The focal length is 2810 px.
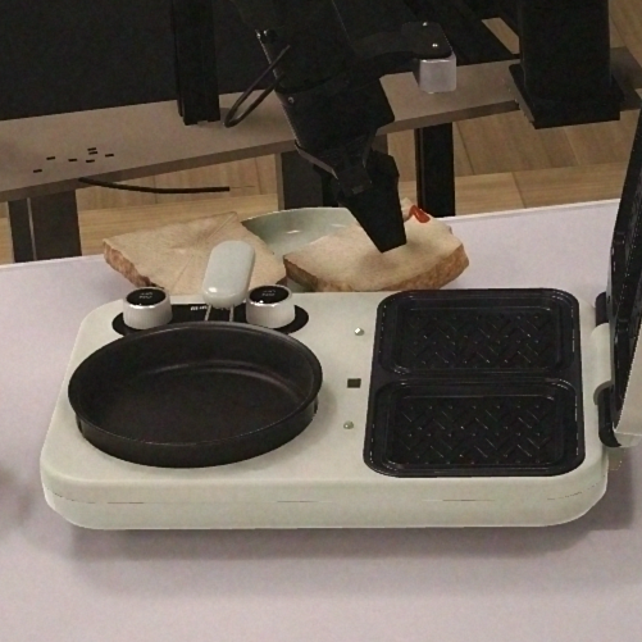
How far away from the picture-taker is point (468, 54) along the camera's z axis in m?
2.513

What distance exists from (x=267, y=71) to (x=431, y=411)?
271 millimetres

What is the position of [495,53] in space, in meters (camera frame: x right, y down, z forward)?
(0.155, -0.238, 2.500)

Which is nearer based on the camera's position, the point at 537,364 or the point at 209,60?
the point at 537,364

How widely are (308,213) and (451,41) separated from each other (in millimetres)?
490

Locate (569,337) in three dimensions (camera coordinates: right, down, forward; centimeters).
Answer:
(16.4, 1.1, 185.7)

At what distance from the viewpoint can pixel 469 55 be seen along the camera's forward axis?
2509 millimetres

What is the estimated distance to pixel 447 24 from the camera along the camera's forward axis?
2.560 meters

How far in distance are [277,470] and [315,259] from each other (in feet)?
1.156

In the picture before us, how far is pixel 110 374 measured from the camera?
72.29 inches

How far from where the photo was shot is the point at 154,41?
2.590 meters

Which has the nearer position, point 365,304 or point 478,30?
point 365,304

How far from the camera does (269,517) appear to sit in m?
1.720

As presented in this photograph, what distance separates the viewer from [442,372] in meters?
1.822

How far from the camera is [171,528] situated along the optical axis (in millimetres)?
1738

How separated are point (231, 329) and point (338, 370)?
7.9 centimetres

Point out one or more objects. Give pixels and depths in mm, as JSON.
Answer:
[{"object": "black round frying pan", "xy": [233, 395], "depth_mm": 1829}, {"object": "light green breakfast machine", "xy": [591, 382], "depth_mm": 1799}]

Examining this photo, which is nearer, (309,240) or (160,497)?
(160,497)
